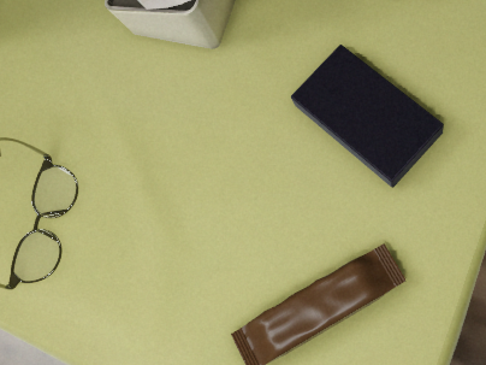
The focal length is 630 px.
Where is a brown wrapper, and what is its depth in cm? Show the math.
Location: (333, 304)
Edge pixels: (239, 354), (395, 261)
Size in the image = √((395 - 239)² + (354 - 261)²) = 182 px
Real size ≈ 17.1 cm
Distance from the camera = focal length · real size / size in the image = 630 · 17.1 / 182 = 59.2 cm
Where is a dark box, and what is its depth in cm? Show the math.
Location: (371, 133)
Edge pixels: (315, 69), (419, 157)
Size in the image = √((419 - 315)² + (157 - 69)²) = 136 px
Real size ≈ 14.2 cm
Distance from the camera = focal length · real size / size in the image = 630 · 14.2 / 136 = 65.8 cm
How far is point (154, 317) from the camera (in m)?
0.63
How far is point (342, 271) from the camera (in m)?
0.58
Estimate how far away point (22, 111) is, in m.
0.73
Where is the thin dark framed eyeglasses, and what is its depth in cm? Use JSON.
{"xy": [34, 260], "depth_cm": 66.4}
